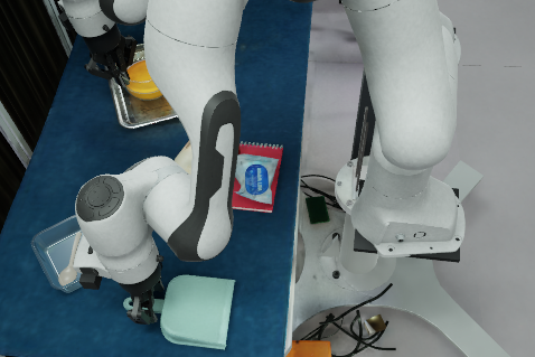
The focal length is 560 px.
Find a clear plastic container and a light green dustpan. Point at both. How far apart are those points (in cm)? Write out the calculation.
Clear plastic container: at (50, 250), depth ≈ 112.3 cm
Light green dustpan: at (196, 315), depth ≈ 102.4 cm
Difference across the image ≈ 32.9 cm
Depth difference = 112.3 − 102.4 = 9.9 cm
Total distance = √(difference across the image² + depth difference²) = √(32.9² + 9.9²) = 34.4 cm
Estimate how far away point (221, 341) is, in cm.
100.1
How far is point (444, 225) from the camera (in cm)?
103.6
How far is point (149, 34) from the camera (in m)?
0.646
